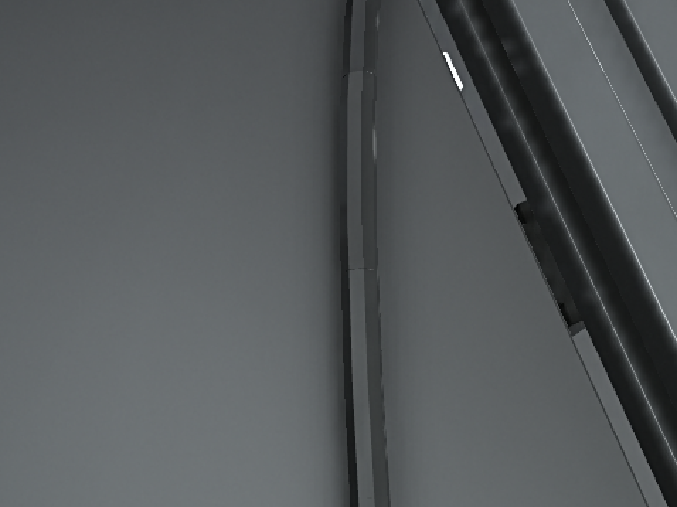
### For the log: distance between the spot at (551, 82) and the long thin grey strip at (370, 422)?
63 millimeters.

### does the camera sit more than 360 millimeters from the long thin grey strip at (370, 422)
No.

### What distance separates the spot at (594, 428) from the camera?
172 millimeters.

